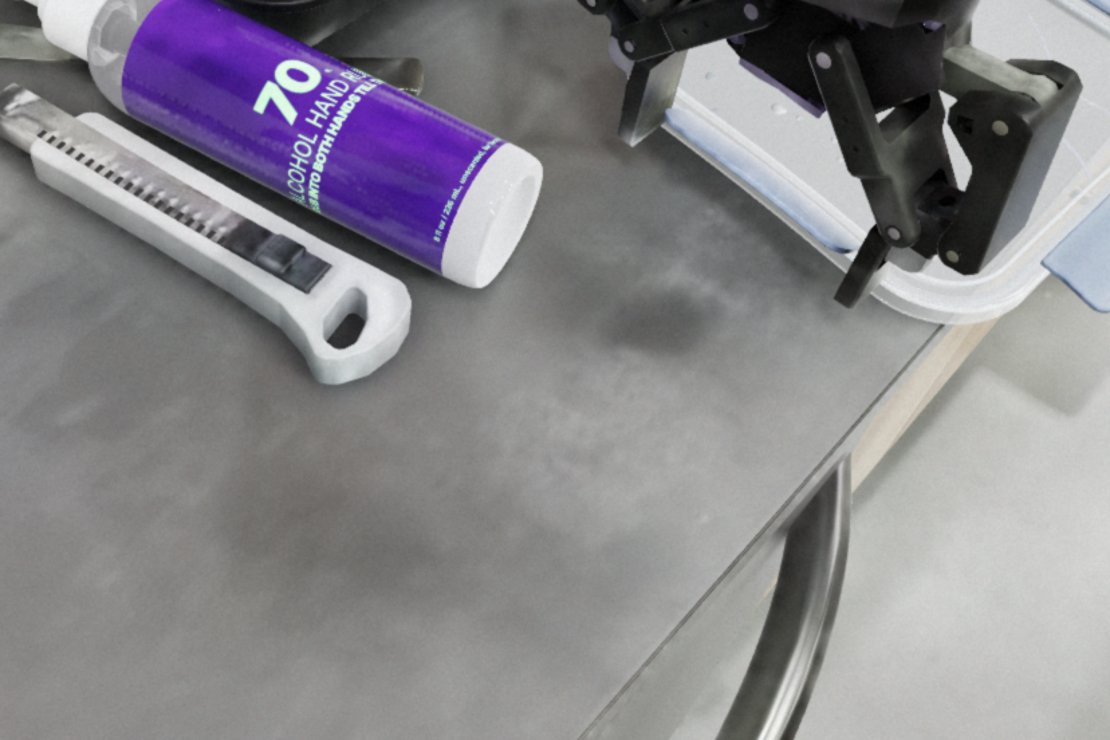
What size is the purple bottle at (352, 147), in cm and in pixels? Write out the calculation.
Physical size: about 15.6 cm
Endpoints: (95, 18), (522, 232)
Size in pixels = sqrt((522 - 95)^2 + (232 - 18)^2) = 478 px
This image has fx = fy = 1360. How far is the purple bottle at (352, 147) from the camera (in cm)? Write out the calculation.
Distance from the camera = focal length * physical size / size in pixels = 1360 * 15.6 / 478 = 44.4 cm
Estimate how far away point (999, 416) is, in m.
1.469
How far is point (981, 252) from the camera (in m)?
0.373
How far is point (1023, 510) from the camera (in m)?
1.406
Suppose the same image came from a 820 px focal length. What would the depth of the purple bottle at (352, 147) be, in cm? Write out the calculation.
Distance from the camera = focal length * physical size / size in pixels = 820 * 15.6 / 478 = 26.8 cm
